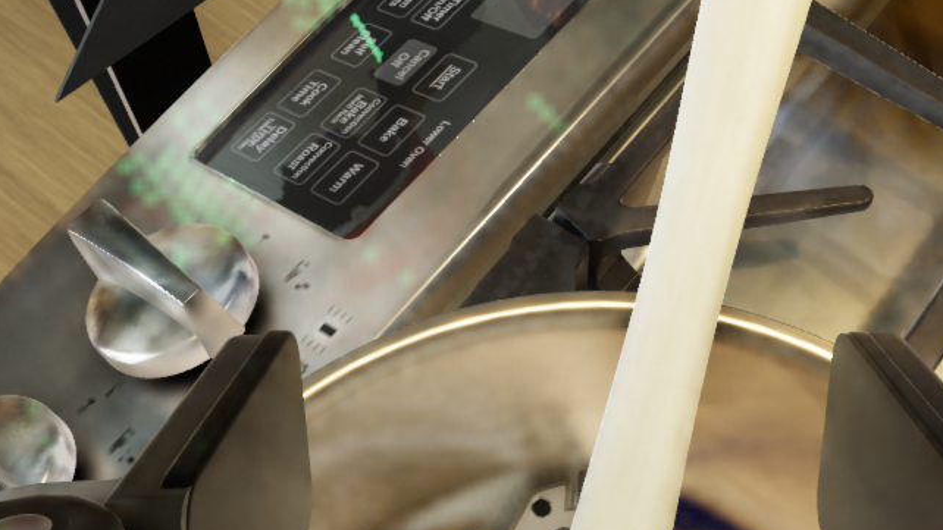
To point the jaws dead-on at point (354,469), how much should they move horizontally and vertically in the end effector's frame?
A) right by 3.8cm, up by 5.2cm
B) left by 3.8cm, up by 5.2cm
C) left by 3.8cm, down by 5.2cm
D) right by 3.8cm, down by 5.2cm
C
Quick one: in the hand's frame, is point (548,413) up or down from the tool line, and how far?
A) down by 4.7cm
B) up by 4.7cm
A
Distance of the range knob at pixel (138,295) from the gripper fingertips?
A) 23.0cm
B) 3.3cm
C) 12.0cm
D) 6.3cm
A
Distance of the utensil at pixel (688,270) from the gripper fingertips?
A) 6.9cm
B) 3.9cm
A
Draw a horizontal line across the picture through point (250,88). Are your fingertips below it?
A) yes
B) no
A
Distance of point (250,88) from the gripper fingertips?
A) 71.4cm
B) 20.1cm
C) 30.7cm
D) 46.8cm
C
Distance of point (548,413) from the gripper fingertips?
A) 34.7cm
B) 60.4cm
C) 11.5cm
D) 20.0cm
C
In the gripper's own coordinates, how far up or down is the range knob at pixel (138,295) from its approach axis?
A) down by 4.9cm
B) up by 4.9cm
A
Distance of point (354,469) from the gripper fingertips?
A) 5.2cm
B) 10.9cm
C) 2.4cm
B
